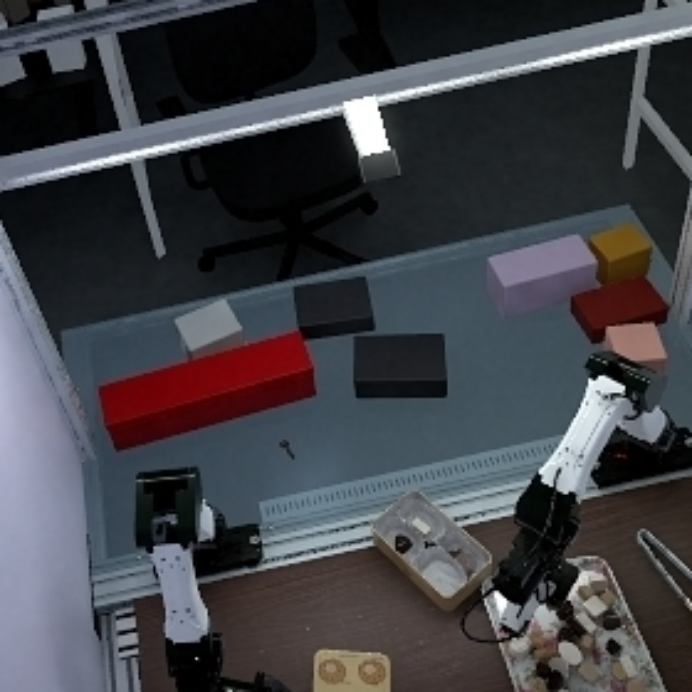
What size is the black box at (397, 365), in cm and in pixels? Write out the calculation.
Real size ≈ 18.1 cm
Edge pixels: (354, 365), (447, 365)
Size in the image = 447 - 354 = 93 px
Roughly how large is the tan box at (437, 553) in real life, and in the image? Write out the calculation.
Real size ≈ 20.1 cm
Edge pixels: (390, 506), (474, 590)
Size in the image = √((474 - 390)² + (590 - 506)²) = 119 px
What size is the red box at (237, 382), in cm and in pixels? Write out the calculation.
Real size ≈ 42.1 cm
Edge pixels: (104, 420), (310, 362)
Size in the image = √((310 - 104)² + (420 - 362)²) = 214 px
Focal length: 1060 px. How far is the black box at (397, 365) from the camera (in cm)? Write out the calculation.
Depth = focal length · real size / size in the image = 1060 · 18.1 / 93 = 206.3 cm
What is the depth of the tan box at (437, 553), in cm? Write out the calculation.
Depth = focal length · real size / size in the image = 1060 · 20.1 / 119 = 179.0 cm
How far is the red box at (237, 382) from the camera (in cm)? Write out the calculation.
Depth = focal length · real size / size in the image = 1060 · 42.1 / 214 = 208.5 cm
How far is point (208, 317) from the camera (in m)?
2.218
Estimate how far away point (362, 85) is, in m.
1.497
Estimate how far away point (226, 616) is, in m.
1.838
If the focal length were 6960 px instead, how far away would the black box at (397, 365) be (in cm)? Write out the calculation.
Depth = focal length · real size / size in the image = 6960 · 18.1 / 93 = 1354.6 cm
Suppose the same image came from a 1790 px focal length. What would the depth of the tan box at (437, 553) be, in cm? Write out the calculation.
Depth = focal length · real size / size in the image = 1790 · 20.1 / 119 = 302.3 cm
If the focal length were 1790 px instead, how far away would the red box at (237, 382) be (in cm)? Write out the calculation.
Depth = focal length · real size / size in the image = 1790 · 42.1 / 214 = 352.1 cm
